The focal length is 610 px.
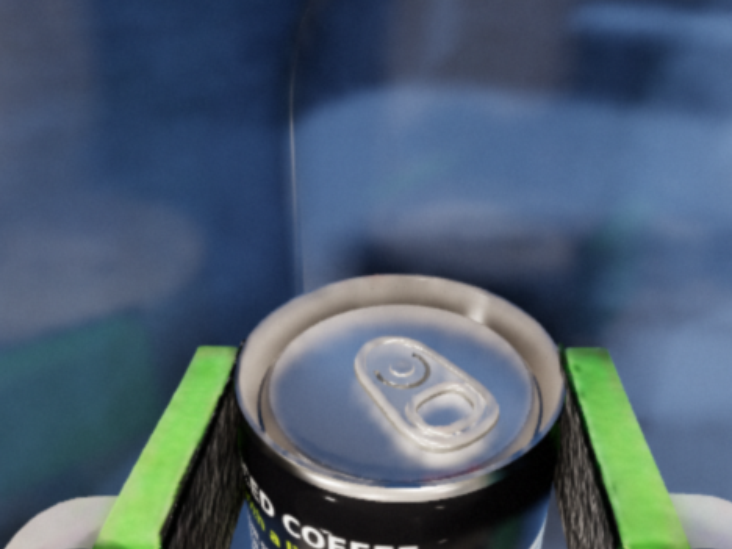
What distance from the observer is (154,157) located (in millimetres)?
91

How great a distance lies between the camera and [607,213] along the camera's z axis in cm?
10.3

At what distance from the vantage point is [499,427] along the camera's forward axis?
90 mm

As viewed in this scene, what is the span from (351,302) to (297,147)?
3.2 cm

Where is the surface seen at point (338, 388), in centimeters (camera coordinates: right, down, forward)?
(-0.4, 1.8, 9.8)

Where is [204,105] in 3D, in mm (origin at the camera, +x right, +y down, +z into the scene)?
(-25, -27, 97)

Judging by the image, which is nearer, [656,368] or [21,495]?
[21,495]

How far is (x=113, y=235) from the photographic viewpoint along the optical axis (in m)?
0.089

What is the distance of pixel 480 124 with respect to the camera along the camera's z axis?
0.104m

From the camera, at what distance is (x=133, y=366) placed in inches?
3.92

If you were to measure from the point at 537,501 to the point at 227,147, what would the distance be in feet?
0.245

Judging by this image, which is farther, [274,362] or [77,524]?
[274,362]

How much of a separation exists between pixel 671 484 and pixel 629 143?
0.242 feet

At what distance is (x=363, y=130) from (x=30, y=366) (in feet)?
0.211

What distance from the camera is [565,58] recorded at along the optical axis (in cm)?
9.3

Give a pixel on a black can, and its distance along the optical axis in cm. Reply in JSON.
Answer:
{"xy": [444, 435], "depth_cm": 8.8}

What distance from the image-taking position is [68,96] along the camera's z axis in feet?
0.245

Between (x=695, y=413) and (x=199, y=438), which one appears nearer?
(x=199, y=438)
